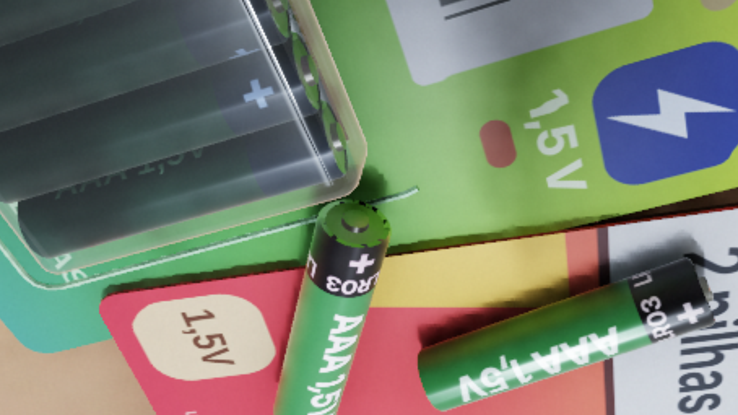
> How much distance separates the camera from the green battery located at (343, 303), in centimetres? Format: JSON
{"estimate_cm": 13.1}
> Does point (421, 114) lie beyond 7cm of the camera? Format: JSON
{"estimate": true}
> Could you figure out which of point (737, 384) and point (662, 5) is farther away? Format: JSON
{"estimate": "point (737, 384)"}
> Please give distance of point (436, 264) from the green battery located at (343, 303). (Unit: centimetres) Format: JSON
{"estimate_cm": 1.7}
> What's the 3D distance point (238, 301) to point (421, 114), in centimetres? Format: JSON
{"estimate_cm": 4.3}
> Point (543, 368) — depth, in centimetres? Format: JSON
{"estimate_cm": 14.1}
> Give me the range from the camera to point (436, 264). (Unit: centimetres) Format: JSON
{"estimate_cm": 14.1}
